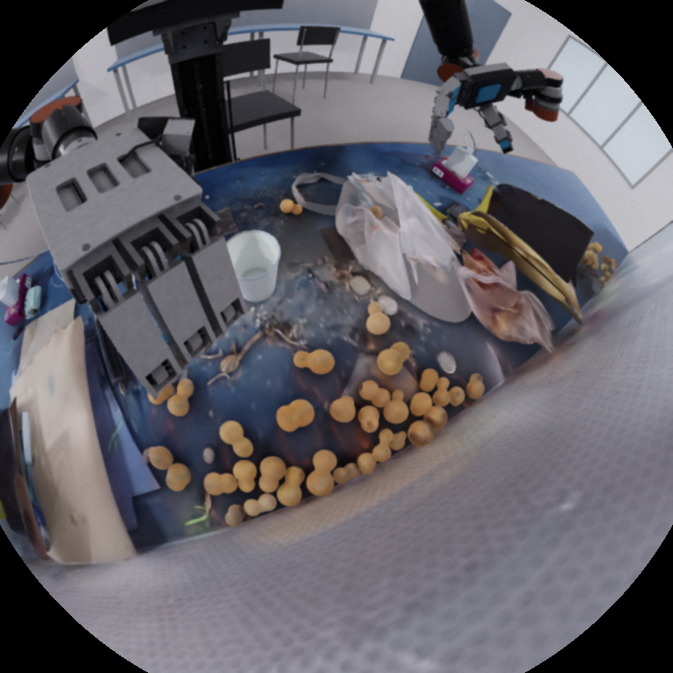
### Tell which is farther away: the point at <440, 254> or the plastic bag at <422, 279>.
plastic bag at <422, 279>

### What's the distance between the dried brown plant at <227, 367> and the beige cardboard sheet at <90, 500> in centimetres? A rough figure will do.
28

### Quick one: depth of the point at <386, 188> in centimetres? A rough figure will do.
36

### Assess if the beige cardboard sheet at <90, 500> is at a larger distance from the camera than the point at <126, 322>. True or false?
true

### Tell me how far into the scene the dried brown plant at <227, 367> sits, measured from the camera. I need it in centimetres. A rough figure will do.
31

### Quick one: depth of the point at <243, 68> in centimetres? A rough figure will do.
83

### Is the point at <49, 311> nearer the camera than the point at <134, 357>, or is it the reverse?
point at <134, 357>

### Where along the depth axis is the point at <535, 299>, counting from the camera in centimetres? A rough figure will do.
36

